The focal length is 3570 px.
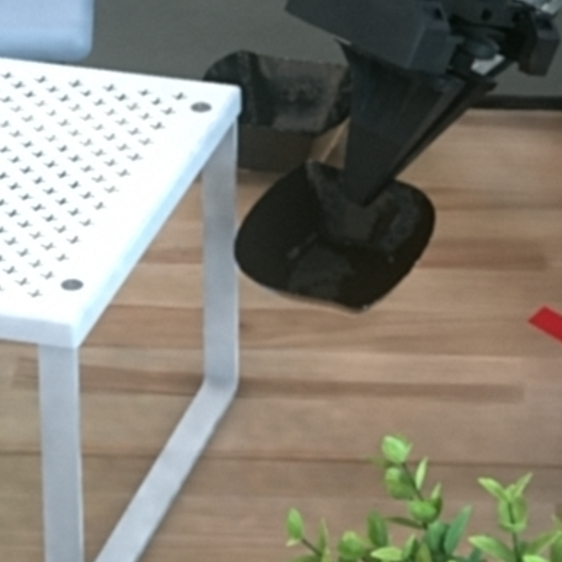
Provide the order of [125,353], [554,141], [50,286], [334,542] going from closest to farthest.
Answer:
1. [50,286]
2. [334,542]
3. [125,353]
4. [554,141]

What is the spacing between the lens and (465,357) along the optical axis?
1.68m

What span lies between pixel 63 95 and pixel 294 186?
0.360ft

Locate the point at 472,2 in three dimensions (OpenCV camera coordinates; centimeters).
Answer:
(8.2, -11.9, 152.3)

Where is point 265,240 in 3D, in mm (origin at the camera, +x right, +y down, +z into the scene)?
(-7, -18, 1558)

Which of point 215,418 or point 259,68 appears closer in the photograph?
point 215,418

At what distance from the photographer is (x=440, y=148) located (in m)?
1.88

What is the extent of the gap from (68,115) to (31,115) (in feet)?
0.05

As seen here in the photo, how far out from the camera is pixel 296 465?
1593mm

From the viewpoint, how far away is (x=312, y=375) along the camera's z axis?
5.463 feet

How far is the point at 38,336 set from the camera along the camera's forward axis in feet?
4.58

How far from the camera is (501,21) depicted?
1550 mm

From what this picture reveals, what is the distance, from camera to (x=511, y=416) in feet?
5.35

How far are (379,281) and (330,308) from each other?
4.1 centimetres

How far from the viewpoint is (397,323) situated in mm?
1710

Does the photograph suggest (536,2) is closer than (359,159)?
No

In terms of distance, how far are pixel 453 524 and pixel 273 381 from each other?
0.37m

